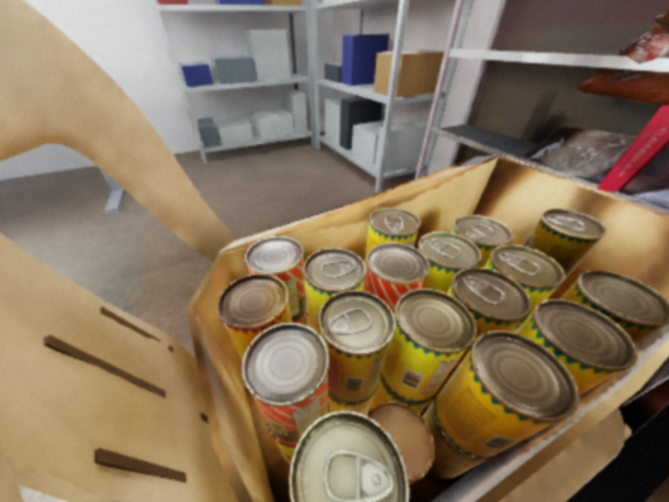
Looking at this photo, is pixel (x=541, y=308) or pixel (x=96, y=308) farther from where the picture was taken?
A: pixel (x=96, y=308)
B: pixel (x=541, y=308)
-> B: pixel (x=541, y=308)
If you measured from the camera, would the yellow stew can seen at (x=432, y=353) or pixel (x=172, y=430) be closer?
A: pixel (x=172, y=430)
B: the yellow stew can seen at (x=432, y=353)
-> A: pixel (x=172, y=430)
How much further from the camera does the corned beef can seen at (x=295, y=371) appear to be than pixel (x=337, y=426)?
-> 2.1 centimetres
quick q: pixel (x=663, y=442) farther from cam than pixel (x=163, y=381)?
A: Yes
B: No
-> A: Yes
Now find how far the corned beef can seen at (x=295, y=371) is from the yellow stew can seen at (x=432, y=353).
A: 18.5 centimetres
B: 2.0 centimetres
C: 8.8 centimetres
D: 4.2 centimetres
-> C: 8.8 centimetres
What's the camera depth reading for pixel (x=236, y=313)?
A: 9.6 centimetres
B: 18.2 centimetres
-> B: 18.2 centimetres
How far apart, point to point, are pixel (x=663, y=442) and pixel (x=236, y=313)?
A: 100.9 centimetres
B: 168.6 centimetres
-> A: 100.9 centimetres
